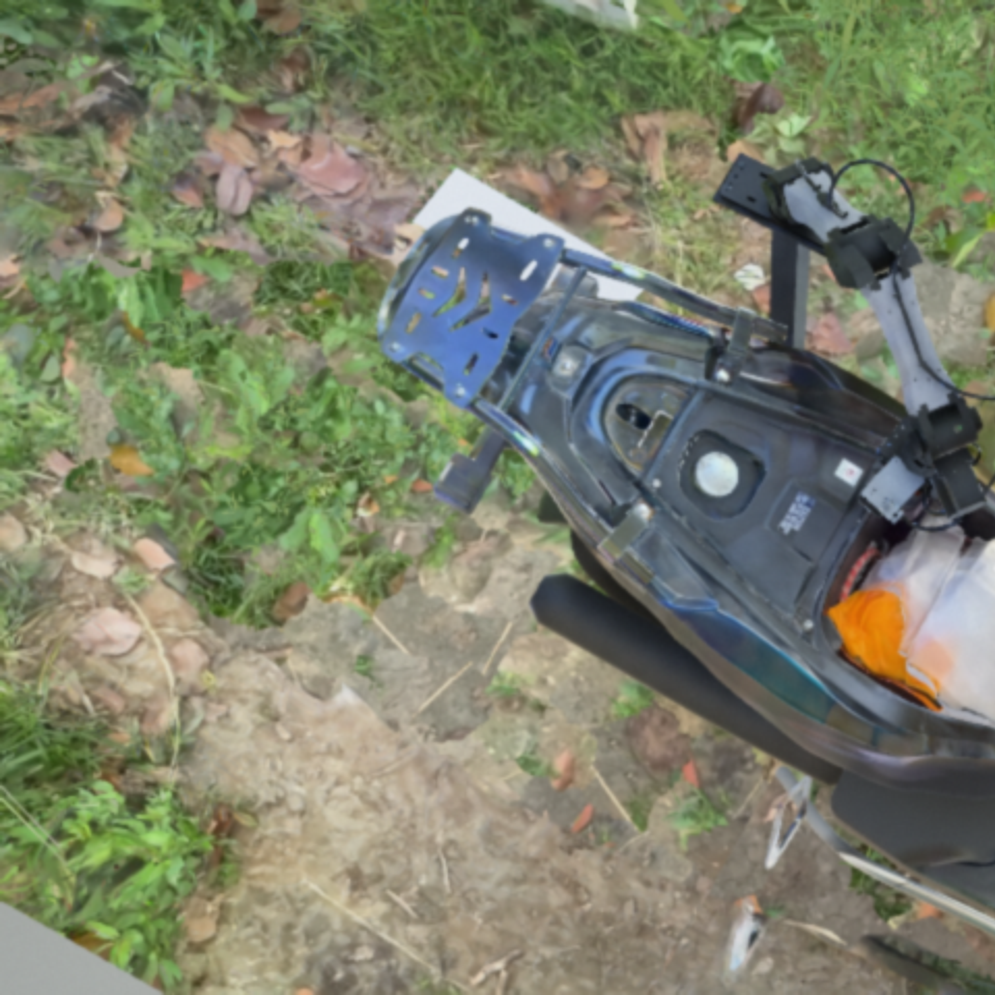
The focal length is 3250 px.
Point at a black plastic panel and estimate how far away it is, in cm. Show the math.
Location: (788, 552)
Edges: (655, 462), (843, 544)
Size in the image = sqrt((843 - 655)**2 + (544 - 462)**2) = 205 px
True size ~ 28.5 cm
Distance from the camera = focal length * true size / size in the image = 3250 * 28.5 / 205 = 451.8 cm
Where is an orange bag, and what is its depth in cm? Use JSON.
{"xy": [857, 618], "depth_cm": 445.2}
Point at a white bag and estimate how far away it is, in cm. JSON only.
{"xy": [979, 660], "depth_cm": 438.1}
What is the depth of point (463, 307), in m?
4.333
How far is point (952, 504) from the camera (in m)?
4.199
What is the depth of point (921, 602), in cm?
442.1
